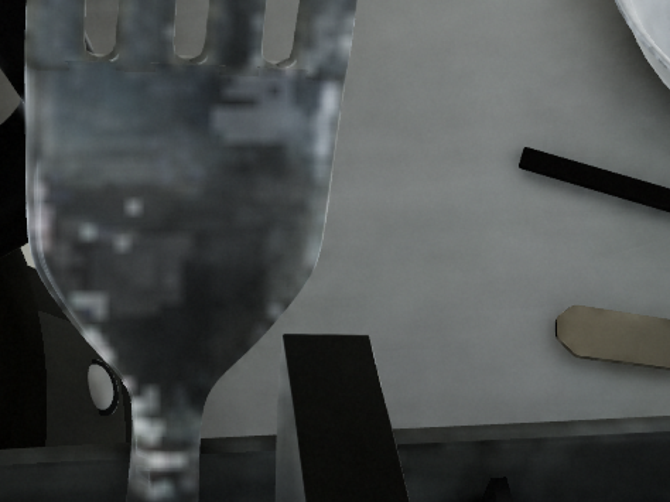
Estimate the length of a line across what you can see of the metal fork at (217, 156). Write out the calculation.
Actual span ≈ 2.6 cm
Edges: (25, 146), (333, 162)
Apparent span = √((333 − 25)² + (162 − 146)²) = 308 px
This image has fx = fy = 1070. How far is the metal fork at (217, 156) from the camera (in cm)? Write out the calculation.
Depth = focal length × actual span ÷ apparent span = 1070 × 2.6 ÷ 308 = 9.0 cm
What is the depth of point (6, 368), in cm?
24.1
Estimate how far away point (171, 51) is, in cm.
8.5
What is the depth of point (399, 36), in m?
0.36
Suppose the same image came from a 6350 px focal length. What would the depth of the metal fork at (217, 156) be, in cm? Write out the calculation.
Depth = focal length × actual span ÷ apparent span = 6350 × 2.6 ÷ 308 = 53.6 cm
